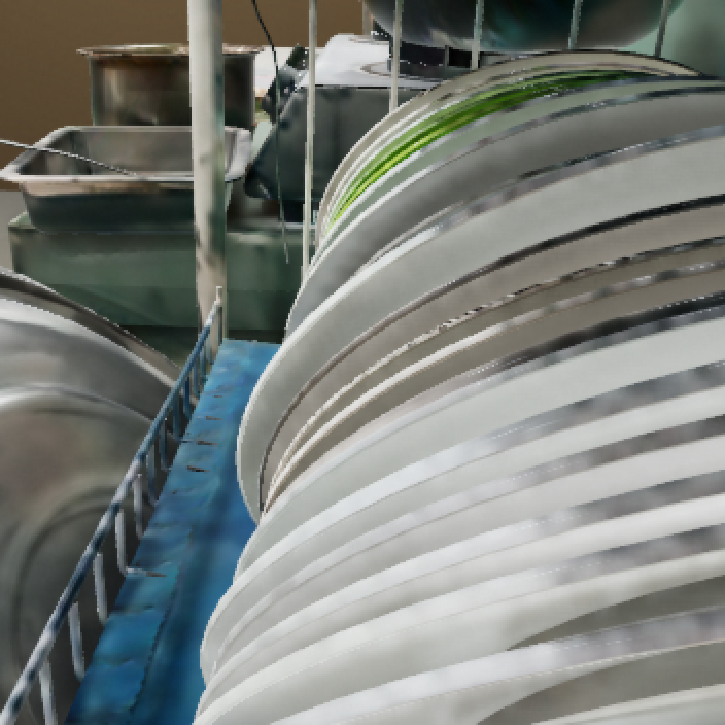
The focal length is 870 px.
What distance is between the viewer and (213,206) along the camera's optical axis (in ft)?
1.88

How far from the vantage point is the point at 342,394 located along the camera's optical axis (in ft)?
0.60

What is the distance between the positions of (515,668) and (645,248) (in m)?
0.12

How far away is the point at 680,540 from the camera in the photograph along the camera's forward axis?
7.3 cm

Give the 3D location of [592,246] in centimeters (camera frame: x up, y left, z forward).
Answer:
(2.1, -4.1, 16.4)

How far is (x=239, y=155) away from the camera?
2.398ft

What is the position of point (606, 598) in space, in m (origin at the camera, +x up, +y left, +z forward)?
(-0.032, -0.032, 0.117)

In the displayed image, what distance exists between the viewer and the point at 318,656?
3.63 inches

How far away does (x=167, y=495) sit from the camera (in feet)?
1.33

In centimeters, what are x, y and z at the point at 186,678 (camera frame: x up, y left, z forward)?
(-11.0, 6.2, 29.3)

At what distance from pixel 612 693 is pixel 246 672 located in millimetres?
50

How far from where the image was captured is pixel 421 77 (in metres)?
0.76

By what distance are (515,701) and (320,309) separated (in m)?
0.09

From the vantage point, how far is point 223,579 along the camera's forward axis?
0.35 m

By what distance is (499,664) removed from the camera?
0.07m
